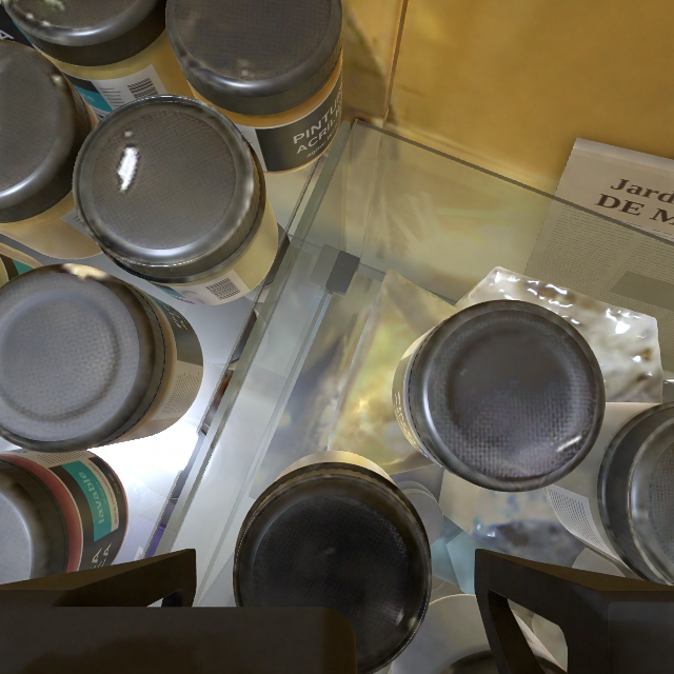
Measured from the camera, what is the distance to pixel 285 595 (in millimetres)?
169

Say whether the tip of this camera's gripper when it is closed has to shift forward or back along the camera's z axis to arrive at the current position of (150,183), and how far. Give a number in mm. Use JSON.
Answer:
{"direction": "forward", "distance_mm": 21}

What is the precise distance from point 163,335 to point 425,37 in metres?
0.171

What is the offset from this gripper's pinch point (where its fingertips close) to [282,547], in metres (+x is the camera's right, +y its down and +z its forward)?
(-0.018, -0.004, 0.006)

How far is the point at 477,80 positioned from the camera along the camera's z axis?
0.784 feet

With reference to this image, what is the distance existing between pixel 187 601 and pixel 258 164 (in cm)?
15.5

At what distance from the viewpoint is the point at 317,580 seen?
0.170m

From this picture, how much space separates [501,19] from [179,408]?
208 millimetres

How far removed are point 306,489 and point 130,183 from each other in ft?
0.413

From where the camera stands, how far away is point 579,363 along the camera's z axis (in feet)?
0.586

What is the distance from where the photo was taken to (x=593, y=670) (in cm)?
9.4

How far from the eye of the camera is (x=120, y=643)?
3.23 inches

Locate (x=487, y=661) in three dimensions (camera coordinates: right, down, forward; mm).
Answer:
(52, 113, 179)

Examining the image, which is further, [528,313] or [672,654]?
[528,313]

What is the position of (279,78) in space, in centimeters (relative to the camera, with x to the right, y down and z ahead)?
(-2.1, -9.7, 19.2)

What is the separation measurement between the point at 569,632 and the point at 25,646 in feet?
0.326

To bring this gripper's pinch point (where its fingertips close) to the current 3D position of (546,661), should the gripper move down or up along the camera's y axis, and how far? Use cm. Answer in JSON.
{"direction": "down", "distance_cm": 3.9}

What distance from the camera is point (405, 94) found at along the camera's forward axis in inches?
10.63

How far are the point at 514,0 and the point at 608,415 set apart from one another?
16.6cm

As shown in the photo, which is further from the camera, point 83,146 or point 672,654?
point 83,146

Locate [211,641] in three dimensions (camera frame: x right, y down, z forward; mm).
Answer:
(-20, 49, 82)

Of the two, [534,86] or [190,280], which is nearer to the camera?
[190,280]

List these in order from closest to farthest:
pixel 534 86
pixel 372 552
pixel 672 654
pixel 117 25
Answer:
pixel 672 654 < pixel 372 552 < pixel 117 25 < pixel 534 86

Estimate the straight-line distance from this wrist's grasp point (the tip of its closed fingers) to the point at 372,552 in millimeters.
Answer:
14

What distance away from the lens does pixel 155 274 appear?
0.194 meters

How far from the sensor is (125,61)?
212 millimetres

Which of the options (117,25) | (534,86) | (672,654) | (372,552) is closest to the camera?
(672,654)
